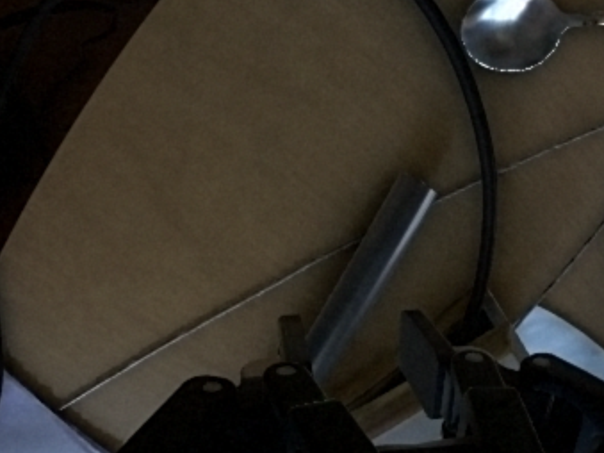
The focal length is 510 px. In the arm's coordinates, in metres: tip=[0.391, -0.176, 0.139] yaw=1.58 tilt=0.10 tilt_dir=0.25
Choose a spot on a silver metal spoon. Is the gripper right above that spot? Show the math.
Silver metal spoon: pixel (515, 40)
Where the gripper would land: (315, 254)
Gap right in the image ≈ 0.096 m
Gap up in the image ≈ 0.106 m
Image right, in the arm's axes = (cos(yaw), sin(yaw)) = (cos(1.58), sin(1.58)) = (-0.009, 1.000)
Image up, in the arm's axes = (-sin(yaw), cos(yaw)) = (-1.000, -0.009)
Move = gap right · image right + gap up · image up = 0.096 · (-0.009, 1.000) + 0.106 · (-1.000, -0.009) = (-0.107, 0.095) m
Goal = tip + move = (0.391, -0.176) + (-0.107, 0.095) = (0.284, -0.081) m
Distance to move = √((-0.107)² + 0.095²) = 0.143 m
Lined up (within 0.02 m)? 0.143 ≥ 0.02, so no
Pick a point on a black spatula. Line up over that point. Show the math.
Black spatula: pixel (387, 225)
Where the gripper would land: (315, 254)
Gap right in the image ≈ 0.029 m
Gap up in the image ≈ 0.020 m
Image right, in the arm's axes = (cos(yaw), sin(yaw)) = (cos(1.58), sin(1.58)) = (-0.009, 1.000)
Image up, in the arm's axes = (-sin(yaw), cos(yaw)) = (-1.000, -0.009)
Move = gap right · image right + gap up · image up = 0.029 · (-0.009, 1.000) + 0.020 · (-1.000, -0.009) = (-0.020, 0.029) m
Goal = tip + move = (0.391, -0.176) + (-0.020, 0.029) = (0.371, -0.147) m
Distance to move = √((-0.020)² + 0.029²) = 0.035 m
Lined up to begin with (within 0.02 m)? 0.035 ≥ 0.02, so no
